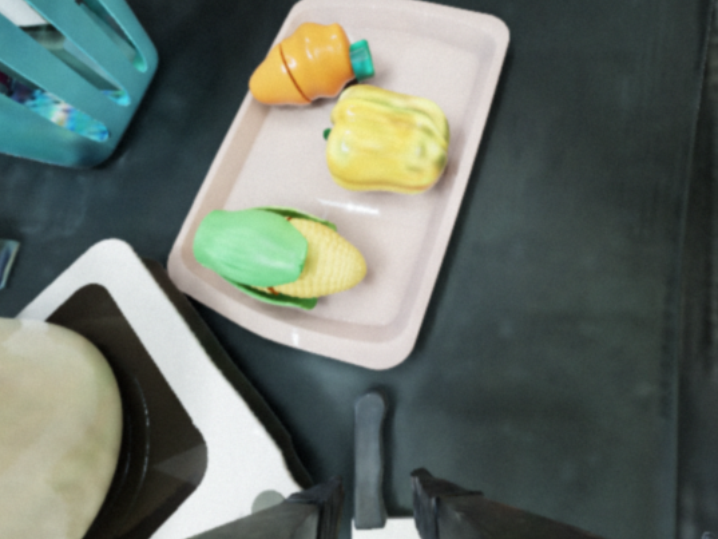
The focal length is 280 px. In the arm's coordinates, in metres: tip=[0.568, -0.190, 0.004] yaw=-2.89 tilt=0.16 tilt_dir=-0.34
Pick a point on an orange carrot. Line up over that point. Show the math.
Orange carrot: at (309, 54)
Where the gripper would land: (387, 436)
Gap right in the picture ≈ -0.035 m
Gap up in the picture ≈ 0.196 m
Picture right, in the arm's axes = (cos(yaw), sin(yaw)) = (cos(-2.89), sin(-2.89)) = (-0.969, -0.249)
Picture up, in the arm's axes = (-sin(yaw), cos(yaw)) = (0.249, -0.969)
Move = gap right × picture right + gap up × picture up = -0.035 × (-0.969, -0.249) + 0.196 × (0.249, -0.969) = (0.083, -0.181) m
New position = tip + move = (0.568, -0.190) + (0.083, -0.181) = (0.651, -0.371) m
Distance to move = √(0.083² + (-0.181)²) = 0.199 m
Lined up before the move (within 0.02 m)? 0.199 ≥ 0.02, so no
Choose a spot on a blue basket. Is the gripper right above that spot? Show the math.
Blue basket: at (62, 110)
Where the gripper would land: (387, 436)
Gap right in the picture ≈ -0.252 m
Gap up in the picture ≈ 0.216 m
Picture right, in the arm's axes = (cos(yaw), sin(yaw)) = (cos(-2.89), sin(-2.89)) = (-0.969, -0.249)
Picture up, in the arm's axes = (-sin(yaw), cos(yaw)) = (0.249, -0.969)
Move = gap right × picture right + gap up × picture up = -0.252 × (-0.969, -0.249) + 0.216 × (0.249, -0.969) = (0.298, -0.147) m
New position = tip + move = (0.568, -0.190) + (0.298, -0.147) = (0.866, -0.337) m
Distance to move = √(0.298² + (-0.147)²) = 0.332 m
Lined up (within 0.02 m)? 0.332 ≥ 0.02, so no
